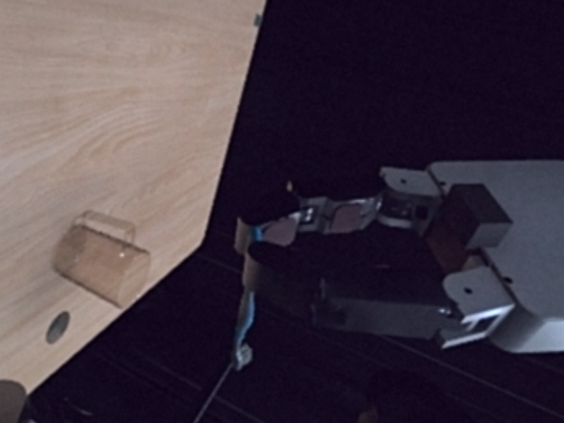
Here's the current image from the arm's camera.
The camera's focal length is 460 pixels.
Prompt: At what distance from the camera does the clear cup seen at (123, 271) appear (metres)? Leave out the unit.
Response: 0.496

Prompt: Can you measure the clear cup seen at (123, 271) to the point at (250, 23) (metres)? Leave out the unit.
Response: 0.587

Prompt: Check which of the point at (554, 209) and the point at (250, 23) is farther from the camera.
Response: point at (250, 23)

